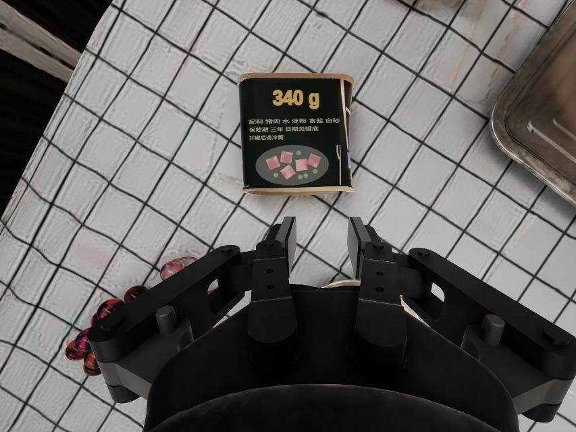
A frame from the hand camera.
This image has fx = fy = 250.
Question: what is distance of the spot at 52,387 to the camera
No need to be exact.
Answer: ~11 inches

Question: what is distance of the black food container near 283,130 to the camera
No need to be exact.
Answer: ~7 inches

Question: what is distance of the spot at 504,351 to the camera
No need to be exact.
Answer: ~3 inches

Question: what is distance of the spot at 375,12 to the camera
No need to be exact.
Answer: ~9 inches

Question: what is distance of the spot at 173,28 to the camera
No need to be exact.
Answer: ~10 inches

Question: what is distance of the spot at 572,152 to the camera
No need to be exact.
Answer: ~8 inches

Question: From the camera, how far is the spot at 104,30? No need to be exact.
Answer: ~10 inches

Question: From the camera, how far is the spot at 538,62? No need to be exact.
Answer: ~8 inches

